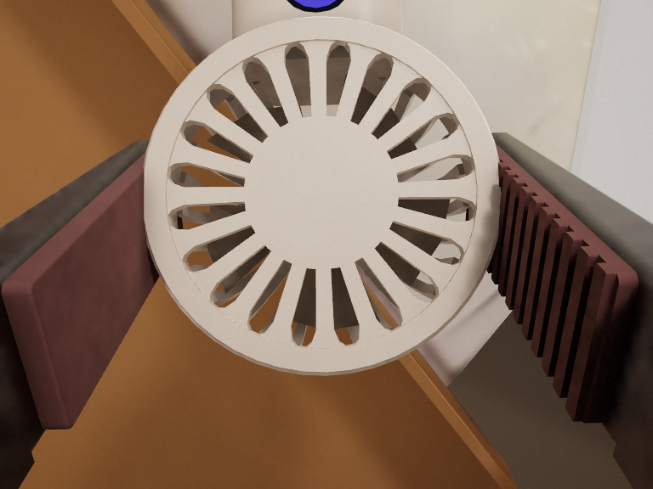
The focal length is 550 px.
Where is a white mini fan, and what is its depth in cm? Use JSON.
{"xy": [286, 176], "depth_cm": 9.0}
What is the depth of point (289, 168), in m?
0.09
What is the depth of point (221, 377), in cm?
23.4
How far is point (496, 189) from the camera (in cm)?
9.0
